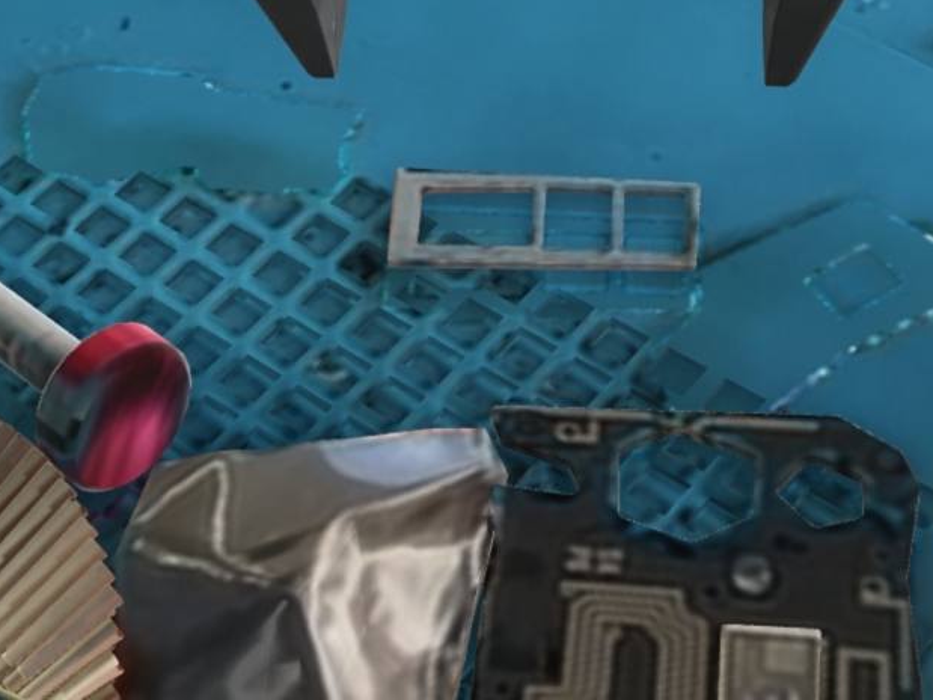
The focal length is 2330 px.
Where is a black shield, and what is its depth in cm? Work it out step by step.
Pixel: (769, 616)
Edge pixels: (490, 552), (910, 552)
Span in the image = 910 - 490 = 420 px
Real span ~ 4.6 cm
Distance from the camera = focal length * real span / span in the image = 2330 * 4.6 / 420 = 25.5 cm
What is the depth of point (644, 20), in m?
0.325
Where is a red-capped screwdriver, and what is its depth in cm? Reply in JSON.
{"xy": [119, 427], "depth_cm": 27.1}
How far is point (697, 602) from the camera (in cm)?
25.5
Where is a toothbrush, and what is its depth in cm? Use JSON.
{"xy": [53, 614], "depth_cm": 25.0}
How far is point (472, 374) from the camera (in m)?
0.285
